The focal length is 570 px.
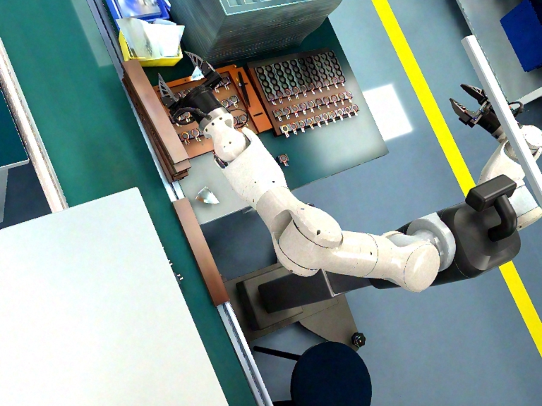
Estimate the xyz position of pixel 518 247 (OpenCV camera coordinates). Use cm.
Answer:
(58.5, 10.6, 133.7)

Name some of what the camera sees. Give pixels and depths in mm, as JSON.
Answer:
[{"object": "brown board", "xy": [163, 128], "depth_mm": 1495}, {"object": "brown strip", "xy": [190, 232], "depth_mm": 1527}, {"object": "aluminium conveyor rail", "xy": [103, 25], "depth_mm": 1596}, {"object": "white papers", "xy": [168, 34], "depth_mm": 1595}, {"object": "yellow box", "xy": [154, 62], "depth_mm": 1599}]

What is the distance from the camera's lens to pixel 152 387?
0.628 m

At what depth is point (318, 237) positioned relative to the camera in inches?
41.38

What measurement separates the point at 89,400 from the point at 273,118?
1.250 m

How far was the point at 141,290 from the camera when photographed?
0.652m

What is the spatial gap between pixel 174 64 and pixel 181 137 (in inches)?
9.13

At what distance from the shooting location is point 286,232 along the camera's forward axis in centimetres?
109.4

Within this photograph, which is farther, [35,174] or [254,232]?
[254,232]

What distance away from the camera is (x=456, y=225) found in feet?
4.167

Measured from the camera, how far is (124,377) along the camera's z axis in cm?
61.8

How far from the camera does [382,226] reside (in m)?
2.791

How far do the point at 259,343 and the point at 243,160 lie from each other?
131.8cm

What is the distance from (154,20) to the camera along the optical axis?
5.298ft

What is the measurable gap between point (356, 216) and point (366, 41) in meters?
1.013

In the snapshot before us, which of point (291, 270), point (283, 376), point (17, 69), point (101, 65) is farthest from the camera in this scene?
point (283, 376)

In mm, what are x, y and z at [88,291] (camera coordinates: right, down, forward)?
(-202, 98, 626)

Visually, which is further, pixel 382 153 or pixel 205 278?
pixel 382 153
